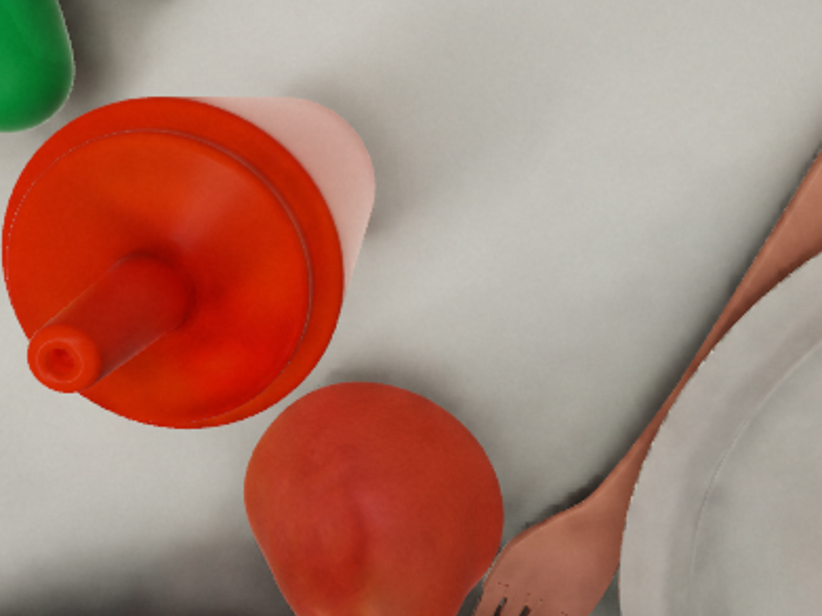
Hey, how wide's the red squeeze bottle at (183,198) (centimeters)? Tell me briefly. 3.4 centimeters wide.
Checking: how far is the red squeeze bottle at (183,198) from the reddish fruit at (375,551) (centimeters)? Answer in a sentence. That's roughly 8.2 centimeters.
